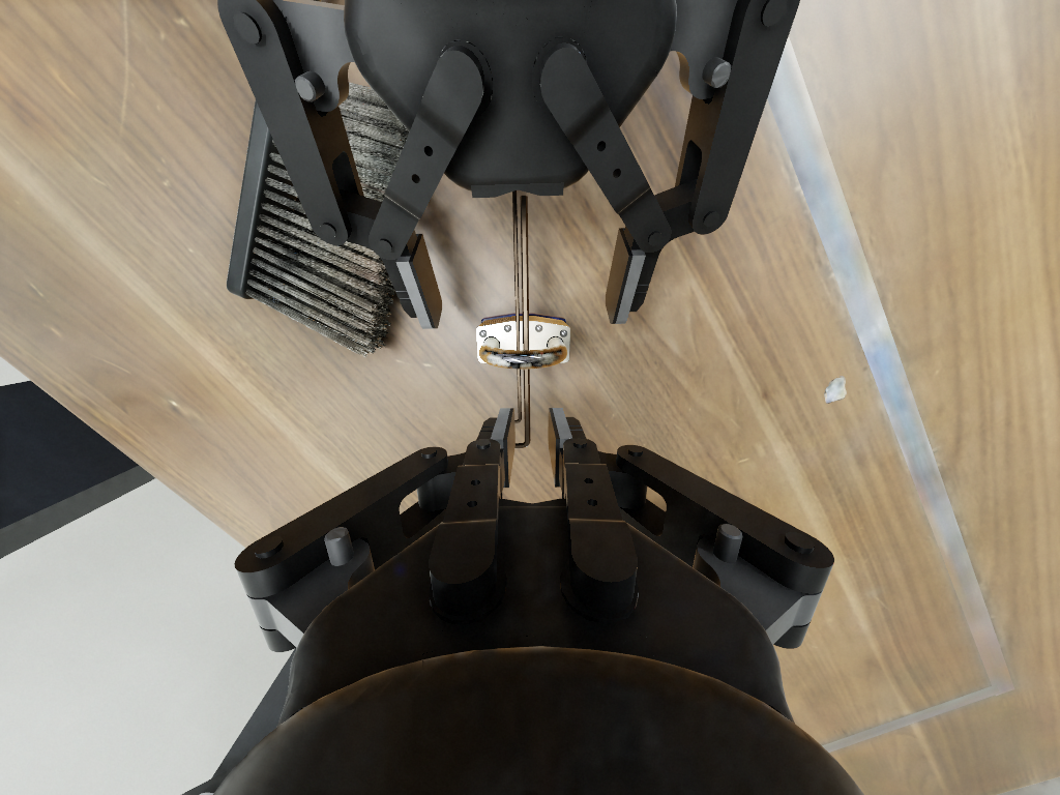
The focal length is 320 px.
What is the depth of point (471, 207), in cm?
17.9
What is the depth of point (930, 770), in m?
0.375
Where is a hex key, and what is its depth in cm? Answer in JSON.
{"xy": [526, 310], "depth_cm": 15.9}
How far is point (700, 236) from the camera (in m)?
0.184
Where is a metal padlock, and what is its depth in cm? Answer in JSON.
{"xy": [496, 350], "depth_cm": 13.6}
